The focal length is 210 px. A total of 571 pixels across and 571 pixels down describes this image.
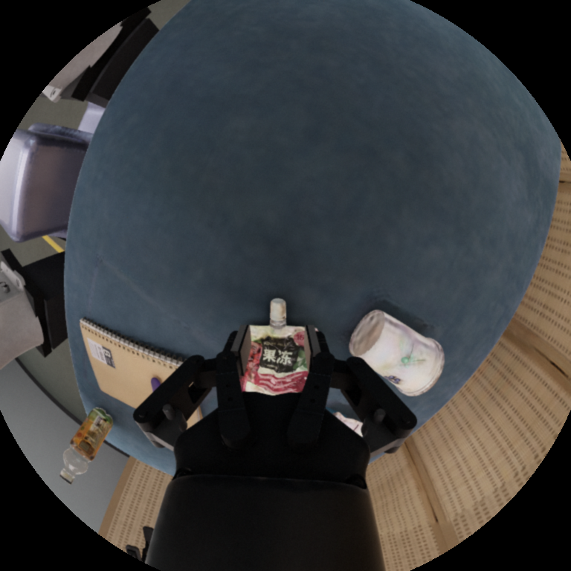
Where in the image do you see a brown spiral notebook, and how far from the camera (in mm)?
(112, 369), 239 mm

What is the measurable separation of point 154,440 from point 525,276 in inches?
20.44

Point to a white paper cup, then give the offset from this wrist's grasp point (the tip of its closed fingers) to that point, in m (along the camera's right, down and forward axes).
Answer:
[381,335], offset (0.092, 0.003, 0.010)

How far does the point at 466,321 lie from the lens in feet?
0.76

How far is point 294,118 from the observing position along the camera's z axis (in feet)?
0.51

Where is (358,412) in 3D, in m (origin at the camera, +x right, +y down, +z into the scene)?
(0.042, 0.072, 0.103)

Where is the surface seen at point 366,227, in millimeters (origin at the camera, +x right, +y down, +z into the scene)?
(78, -55, 190)

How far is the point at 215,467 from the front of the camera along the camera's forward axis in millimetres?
57

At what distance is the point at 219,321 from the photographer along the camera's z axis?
0.22 m

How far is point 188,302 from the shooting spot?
0.21 meters

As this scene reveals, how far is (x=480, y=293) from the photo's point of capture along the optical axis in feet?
0.71

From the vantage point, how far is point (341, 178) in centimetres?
17.4

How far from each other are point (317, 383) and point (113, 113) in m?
0.33

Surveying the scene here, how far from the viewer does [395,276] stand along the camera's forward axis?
0.21m

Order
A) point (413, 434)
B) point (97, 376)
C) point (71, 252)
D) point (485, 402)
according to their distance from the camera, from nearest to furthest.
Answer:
point (71, 252) < point (97, 376) < point (485, 402) < point (413, 434)

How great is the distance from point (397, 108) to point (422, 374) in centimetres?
27.3

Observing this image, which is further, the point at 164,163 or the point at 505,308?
the point at 505,308

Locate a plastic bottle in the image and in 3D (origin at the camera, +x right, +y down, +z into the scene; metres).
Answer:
[94,427], at (-0.410, 0.303, 0.253)

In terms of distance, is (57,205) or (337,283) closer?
(337,283)

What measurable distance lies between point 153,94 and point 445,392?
2.026ft
